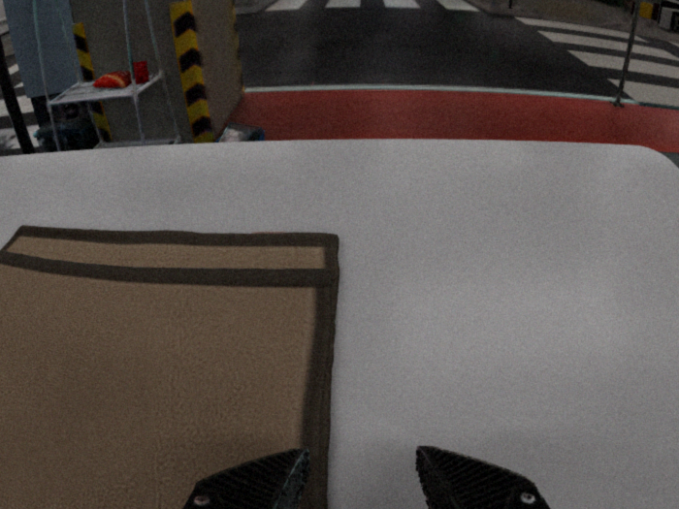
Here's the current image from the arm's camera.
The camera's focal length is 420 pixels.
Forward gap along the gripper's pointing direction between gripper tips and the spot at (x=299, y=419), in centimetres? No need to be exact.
about 5 cm

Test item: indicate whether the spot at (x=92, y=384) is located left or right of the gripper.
left

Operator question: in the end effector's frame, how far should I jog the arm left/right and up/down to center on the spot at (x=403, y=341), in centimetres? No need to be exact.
3 cm to the right and 2 cm up

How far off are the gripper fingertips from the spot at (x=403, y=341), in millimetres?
about 102 mm

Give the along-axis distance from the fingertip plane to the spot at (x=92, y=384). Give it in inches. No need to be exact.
about 2 in

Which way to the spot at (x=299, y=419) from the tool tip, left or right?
left

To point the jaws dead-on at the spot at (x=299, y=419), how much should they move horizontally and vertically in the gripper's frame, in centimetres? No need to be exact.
3 cm to the left and 1 cm down

